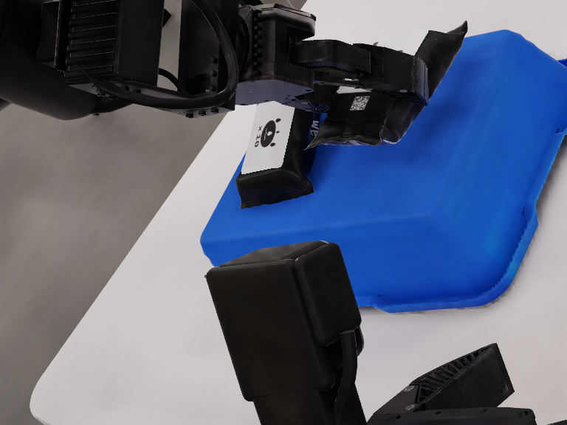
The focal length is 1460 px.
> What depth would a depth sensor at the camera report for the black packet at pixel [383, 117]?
I'd say 1.035 metres.
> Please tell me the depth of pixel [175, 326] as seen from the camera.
Around 1.335 metres.
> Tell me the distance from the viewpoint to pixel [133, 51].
It's roughly 0.899 metres from the lens.
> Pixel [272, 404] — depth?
I'd estimate 0.521 metres.
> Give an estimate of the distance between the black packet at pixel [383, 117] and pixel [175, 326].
About 0.386 metres, straight-line.
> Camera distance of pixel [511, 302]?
About 1.049 metres.
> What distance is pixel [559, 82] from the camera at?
About 1.136 metres from the camera.
